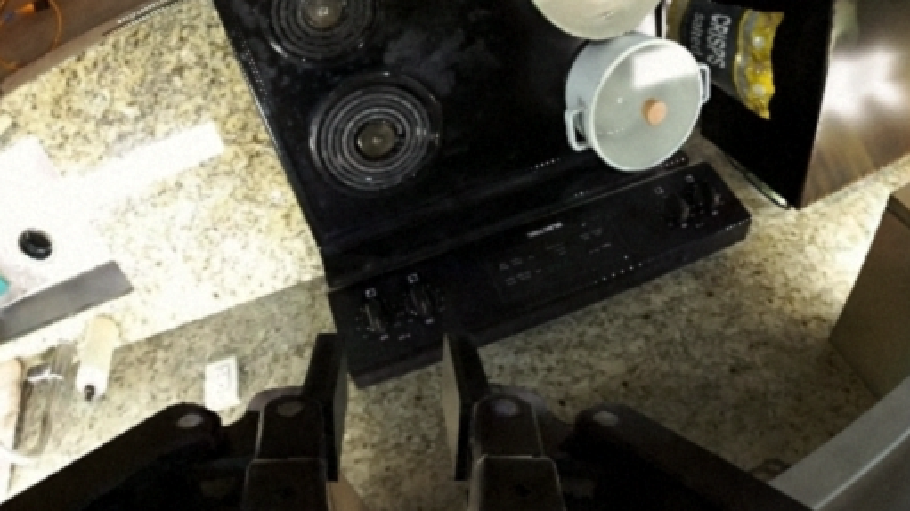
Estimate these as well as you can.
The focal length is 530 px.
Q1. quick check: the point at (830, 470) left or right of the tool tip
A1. right

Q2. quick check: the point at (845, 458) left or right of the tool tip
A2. right

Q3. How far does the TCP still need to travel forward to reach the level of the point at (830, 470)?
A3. 2.3 cm

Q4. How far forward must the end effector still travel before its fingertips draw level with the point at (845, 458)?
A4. 2.5 cm

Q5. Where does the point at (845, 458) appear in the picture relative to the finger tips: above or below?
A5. below

